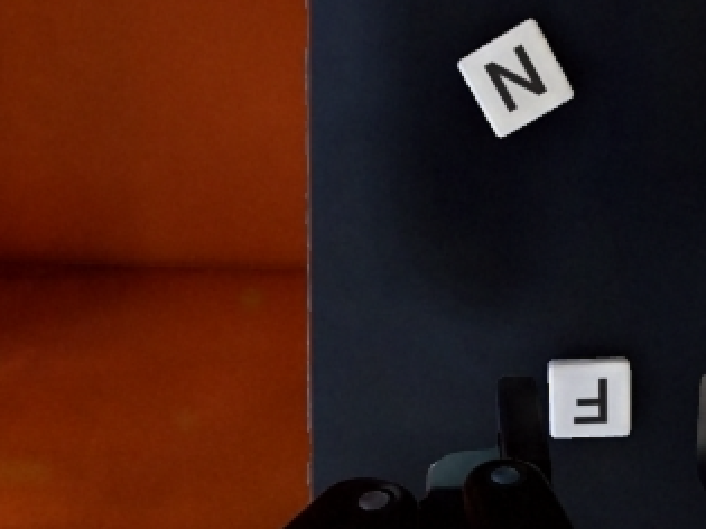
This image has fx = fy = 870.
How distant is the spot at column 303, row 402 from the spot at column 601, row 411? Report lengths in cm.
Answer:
Around 36.3 centimetres.
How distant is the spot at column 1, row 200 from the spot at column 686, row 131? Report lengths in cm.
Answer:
Around 61.3 centimetres.
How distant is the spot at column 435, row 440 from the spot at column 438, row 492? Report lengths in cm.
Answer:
Around 8.2 centimetres.
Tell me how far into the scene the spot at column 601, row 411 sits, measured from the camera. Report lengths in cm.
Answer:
I'd say 19.8 centimetres.
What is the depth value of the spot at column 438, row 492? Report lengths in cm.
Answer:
That's 13.0 centimetres.
